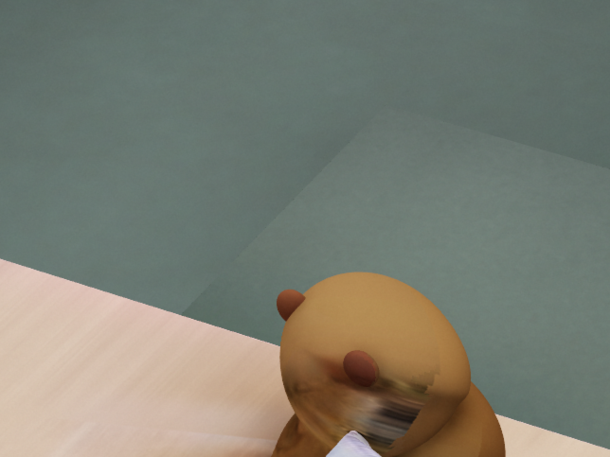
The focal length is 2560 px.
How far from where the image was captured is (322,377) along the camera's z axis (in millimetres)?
1268

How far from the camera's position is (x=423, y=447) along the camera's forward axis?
1292 millimetres

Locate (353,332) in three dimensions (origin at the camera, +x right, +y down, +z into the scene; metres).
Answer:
(0.024, 0.051, 1.263)

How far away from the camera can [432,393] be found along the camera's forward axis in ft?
4.12

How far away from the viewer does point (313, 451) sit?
1.32m

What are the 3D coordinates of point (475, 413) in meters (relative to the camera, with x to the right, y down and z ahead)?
(0.087, 0.094, 1.304)

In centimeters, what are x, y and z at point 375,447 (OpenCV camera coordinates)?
(3.5, 10.9, 128.0)

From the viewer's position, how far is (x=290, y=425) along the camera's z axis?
1359 millimetres

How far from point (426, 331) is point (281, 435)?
0.13m

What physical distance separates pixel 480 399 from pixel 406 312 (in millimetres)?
74

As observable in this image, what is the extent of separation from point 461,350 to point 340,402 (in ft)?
0.22

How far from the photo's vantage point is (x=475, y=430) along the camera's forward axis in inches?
51.06

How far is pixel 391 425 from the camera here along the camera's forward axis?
4.158ft

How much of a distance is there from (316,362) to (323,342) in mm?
11

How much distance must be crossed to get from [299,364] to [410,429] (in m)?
0.06

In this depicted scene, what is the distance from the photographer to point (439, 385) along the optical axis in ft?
4.12

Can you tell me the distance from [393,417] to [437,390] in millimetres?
27

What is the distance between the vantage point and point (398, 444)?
1.28 meters
